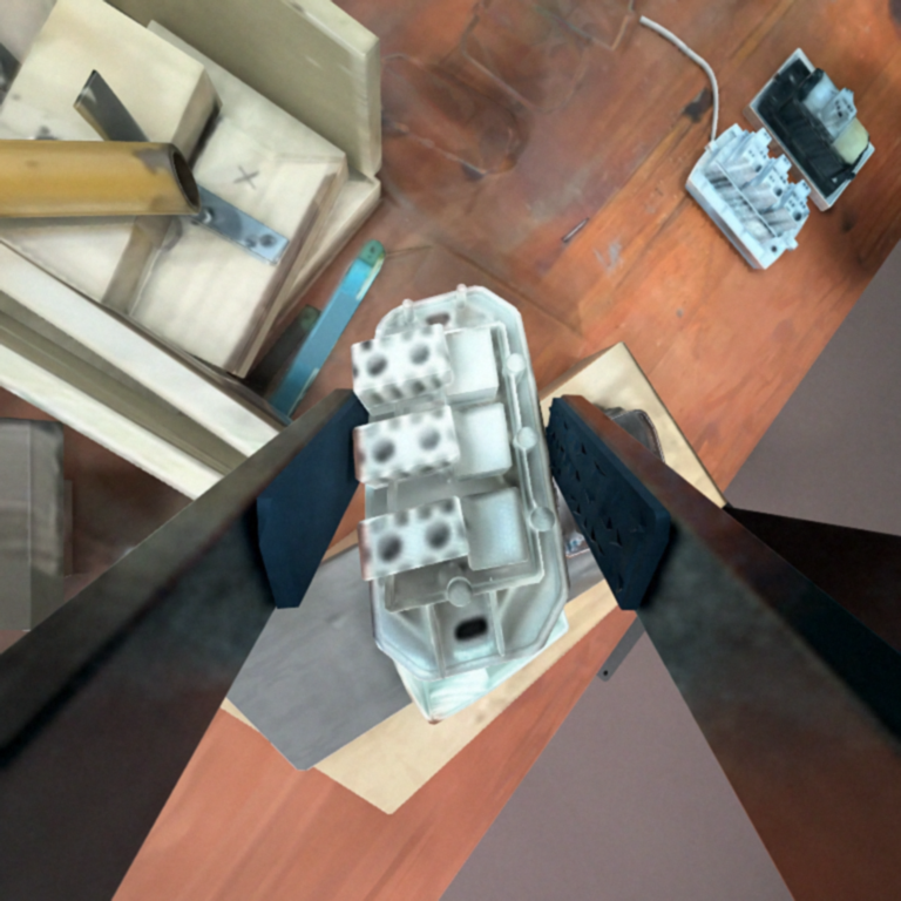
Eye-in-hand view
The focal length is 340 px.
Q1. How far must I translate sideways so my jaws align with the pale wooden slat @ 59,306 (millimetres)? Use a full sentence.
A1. With respect to the gripper tips, the lateral displacement of the pale wooden slat @ 59,306 is 186 mm left.

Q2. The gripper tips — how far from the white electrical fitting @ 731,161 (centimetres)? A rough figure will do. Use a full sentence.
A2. The straight-line distance between the gripper tips and the white electrical fitting @ 731,161 is 37 cm.

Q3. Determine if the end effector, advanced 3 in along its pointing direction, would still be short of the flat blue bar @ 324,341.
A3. yes

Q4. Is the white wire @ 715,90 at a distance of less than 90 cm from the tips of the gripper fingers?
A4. yes

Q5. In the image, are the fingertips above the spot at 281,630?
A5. Yes.

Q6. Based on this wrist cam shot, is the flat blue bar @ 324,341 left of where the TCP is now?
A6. yes

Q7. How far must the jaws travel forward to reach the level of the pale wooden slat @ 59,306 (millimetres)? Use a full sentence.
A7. The forward offset of the pale wooden slat @ 59,306 from the gripper's fingertips along the gripper's axis is 82 mm.

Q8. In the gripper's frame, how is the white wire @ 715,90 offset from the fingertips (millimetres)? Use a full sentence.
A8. The hand-frame displacement from the fingertips to the white wire @ 715,90 is 226 mm right, 189 mm up and 320 mm forward.

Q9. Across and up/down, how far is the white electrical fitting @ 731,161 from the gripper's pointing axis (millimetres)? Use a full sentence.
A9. The sideways and vertical offset from the gripper's axis to the white electrical fitting @ 731,161 is 222 mm right and 126 mm up.

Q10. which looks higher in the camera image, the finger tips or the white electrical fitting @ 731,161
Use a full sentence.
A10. In the camera image, the white electrical fitting @ 731,161 appears higher than the finger tips.

